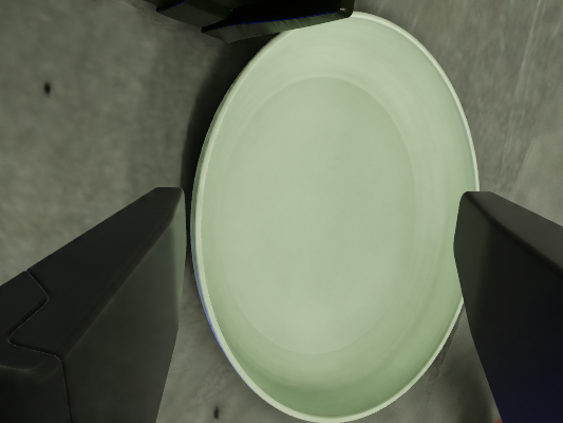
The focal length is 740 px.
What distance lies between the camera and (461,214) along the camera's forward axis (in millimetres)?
109

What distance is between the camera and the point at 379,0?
402mm

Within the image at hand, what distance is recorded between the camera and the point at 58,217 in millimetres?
287

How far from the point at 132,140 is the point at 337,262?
0.131m

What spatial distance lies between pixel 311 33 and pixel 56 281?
29.1 centimetres

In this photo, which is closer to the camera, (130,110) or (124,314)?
(124,314)

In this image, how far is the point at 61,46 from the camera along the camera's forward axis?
11.20 inches

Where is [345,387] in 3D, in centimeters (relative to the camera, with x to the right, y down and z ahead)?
(3.3, 9.0, 38.1)

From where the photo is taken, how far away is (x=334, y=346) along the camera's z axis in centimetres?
38.5

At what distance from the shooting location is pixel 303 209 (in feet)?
1.201

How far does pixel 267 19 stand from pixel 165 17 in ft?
0.157

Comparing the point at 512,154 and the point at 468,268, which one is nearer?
the point at 468,268

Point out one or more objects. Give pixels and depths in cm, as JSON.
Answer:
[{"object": "green plate", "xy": [363, 290], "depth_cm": 39.8}]

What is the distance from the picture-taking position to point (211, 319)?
304 mm

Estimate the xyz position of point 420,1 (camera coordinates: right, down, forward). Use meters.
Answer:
(0.079, -0.119, 0.424)

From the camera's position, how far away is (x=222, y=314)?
332mm

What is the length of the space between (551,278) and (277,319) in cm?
28.3

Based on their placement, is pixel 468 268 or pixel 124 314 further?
pixel 468 268
